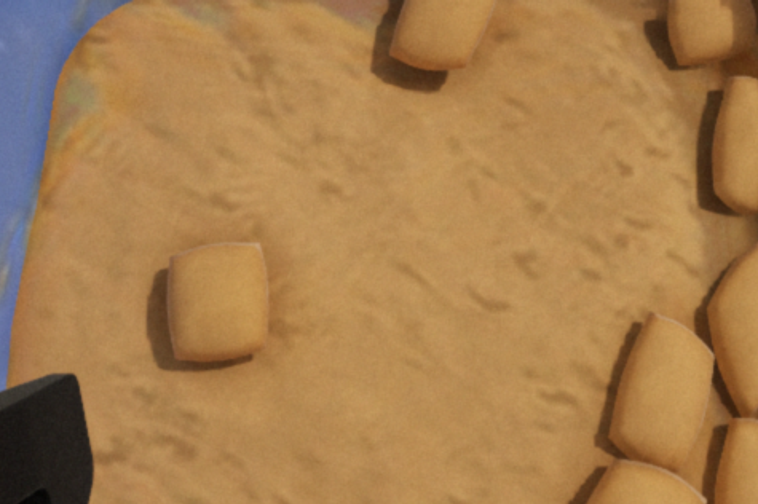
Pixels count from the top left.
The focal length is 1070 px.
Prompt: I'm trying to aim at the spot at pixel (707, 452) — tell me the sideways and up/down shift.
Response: right 68mm / down 84mm

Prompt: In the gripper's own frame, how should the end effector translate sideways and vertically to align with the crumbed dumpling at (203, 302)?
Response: left 55mm / down 48mm

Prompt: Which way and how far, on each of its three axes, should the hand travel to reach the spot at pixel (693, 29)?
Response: right 68mm / up 1mm / forward 182mm

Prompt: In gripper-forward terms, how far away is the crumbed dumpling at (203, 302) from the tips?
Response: 124mm

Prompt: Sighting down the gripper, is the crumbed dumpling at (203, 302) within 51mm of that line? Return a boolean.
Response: false

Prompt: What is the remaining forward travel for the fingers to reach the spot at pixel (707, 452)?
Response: 113mm

